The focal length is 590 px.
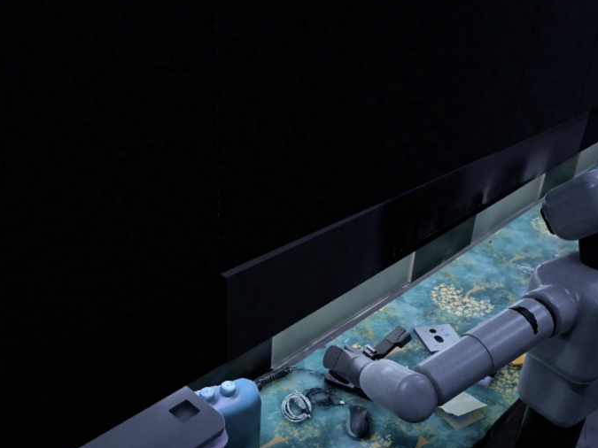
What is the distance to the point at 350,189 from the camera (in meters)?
0.988

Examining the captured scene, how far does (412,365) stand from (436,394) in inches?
29.08

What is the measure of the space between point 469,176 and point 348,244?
443mm

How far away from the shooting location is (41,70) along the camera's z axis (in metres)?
0.542

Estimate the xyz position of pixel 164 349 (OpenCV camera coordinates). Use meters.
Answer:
(-0.177, 0.165, 0.765)

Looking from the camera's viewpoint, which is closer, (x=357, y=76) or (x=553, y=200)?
(x=357, y=76)

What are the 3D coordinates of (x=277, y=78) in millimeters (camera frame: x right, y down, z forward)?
(-28, -191, 773)

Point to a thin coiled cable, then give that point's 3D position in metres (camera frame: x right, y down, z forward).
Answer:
(329,394), at (0.083, 0.470, 1.613)

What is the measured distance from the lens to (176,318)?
763 millimetres

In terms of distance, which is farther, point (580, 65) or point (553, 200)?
point (580, 65)

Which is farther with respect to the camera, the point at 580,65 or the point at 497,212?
the point at 497,212

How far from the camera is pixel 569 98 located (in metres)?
1.638

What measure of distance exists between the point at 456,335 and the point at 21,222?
1572 mm

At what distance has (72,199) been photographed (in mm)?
609

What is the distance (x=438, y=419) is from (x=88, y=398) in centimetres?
111.7

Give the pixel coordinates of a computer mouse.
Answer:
(361, 431)

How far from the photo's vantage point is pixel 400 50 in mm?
960

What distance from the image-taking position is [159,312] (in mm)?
736

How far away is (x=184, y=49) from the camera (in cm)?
65.1

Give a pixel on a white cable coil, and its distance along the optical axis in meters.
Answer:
(300, 405), 1.562 meters
